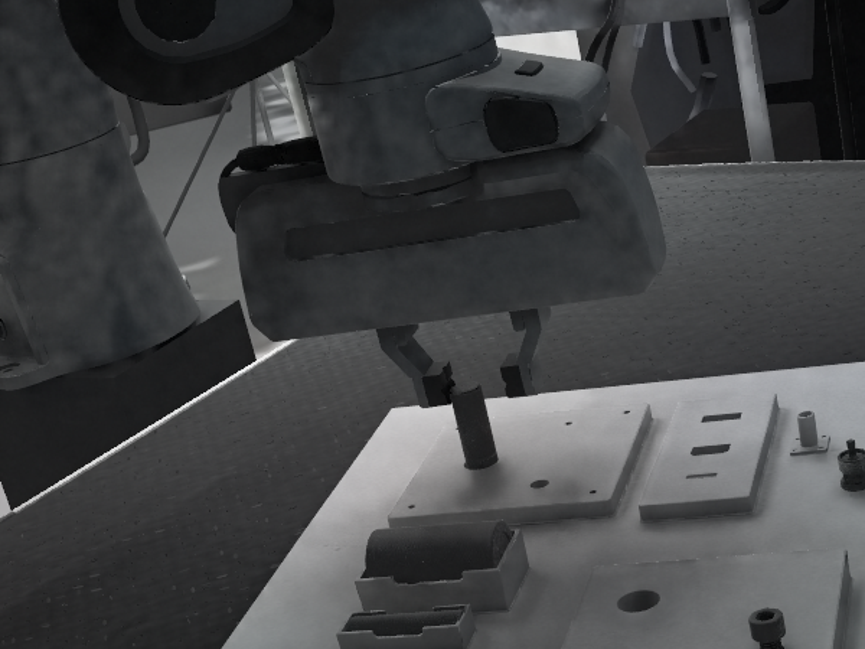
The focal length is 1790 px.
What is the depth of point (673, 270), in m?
1.14
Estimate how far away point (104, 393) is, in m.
1.18
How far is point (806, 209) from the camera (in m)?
1.20
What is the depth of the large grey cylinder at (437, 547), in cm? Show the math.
Actual size ≈ 2.5 cm
Edges: (436, 525), (440, 581)
Apparent size = sqrt((440 - 436)^2 + (581 - 525)^2) = 56 px
Depth = focal length * actual size / apparent size = 1790 * 2.5 / 56 = 79.9 cm
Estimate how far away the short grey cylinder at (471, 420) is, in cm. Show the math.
Actual size ≈ 4.3 cm
Edges: (463, 382), (483, 468)
Apparent size = sqrt((483 - 463)^2 + (468 - 382)^2) = 88 px
Depth = focal length * actual size / apparent size = 1790 * 4.3 / 88 = 87.5 cm
